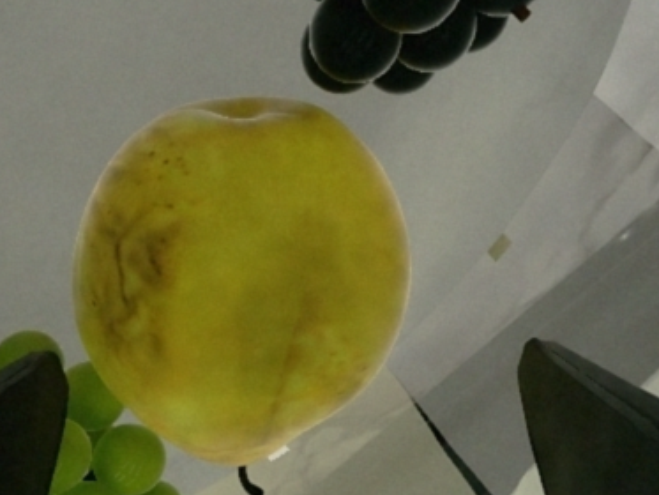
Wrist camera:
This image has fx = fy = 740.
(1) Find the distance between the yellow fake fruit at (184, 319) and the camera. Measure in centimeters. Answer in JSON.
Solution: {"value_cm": 13.2}
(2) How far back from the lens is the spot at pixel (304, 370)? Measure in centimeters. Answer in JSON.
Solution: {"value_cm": 14.0}
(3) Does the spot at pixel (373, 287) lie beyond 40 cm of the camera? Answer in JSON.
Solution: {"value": false}
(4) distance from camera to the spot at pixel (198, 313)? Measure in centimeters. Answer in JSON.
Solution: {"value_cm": 13.2}
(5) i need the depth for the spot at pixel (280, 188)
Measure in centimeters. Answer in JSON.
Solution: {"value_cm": 13.4}
